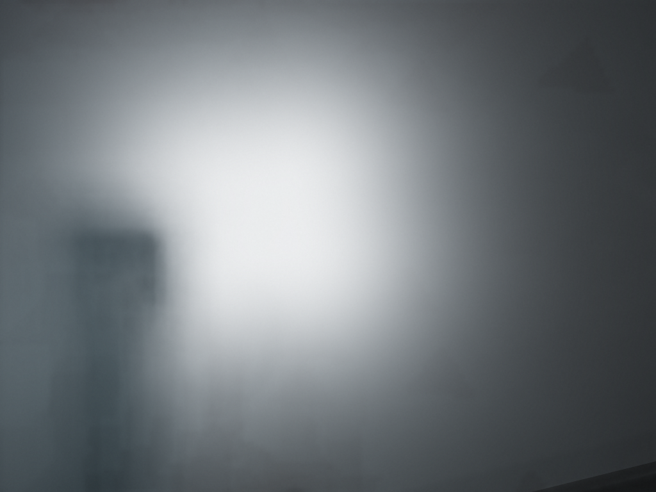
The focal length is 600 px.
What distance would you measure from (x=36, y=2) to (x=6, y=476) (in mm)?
174

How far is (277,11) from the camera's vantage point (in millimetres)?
239

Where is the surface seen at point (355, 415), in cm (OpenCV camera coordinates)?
(1.1, 7.0, 24.9)

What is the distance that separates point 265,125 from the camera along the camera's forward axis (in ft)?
0.78

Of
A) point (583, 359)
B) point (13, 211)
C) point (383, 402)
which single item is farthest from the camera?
point (583, 359)

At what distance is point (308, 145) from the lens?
24.3 cm

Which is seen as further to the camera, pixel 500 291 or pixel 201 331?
pixel 500 291

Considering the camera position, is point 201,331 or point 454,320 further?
point 454,320

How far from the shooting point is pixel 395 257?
251 mm

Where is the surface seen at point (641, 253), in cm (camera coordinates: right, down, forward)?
(14.6, 0.3, 27.8)

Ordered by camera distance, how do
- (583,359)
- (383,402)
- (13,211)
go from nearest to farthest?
(13,211)
(383,402)
(583,359)

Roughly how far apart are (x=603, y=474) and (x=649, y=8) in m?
0.22

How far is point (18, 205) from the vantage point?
0.718 feet

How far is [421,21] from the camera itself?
25.2cm

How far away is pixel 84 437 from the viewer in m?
0.23

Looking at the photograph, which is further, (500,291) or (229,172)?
(500,291)

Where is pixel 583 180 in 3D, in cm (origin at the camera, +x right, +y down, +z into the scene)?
(11.5, -2.9, 27.1)

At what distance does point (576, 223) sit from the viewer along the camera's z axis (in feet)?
0.89

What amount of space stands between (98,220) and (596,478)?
244mm

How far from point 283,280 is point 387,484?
97 mm

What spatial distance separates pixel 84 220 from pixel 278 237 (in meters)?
0.07

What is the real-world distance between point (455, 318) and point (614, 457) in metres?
0.10

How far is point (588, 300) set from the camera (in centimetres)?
27.2
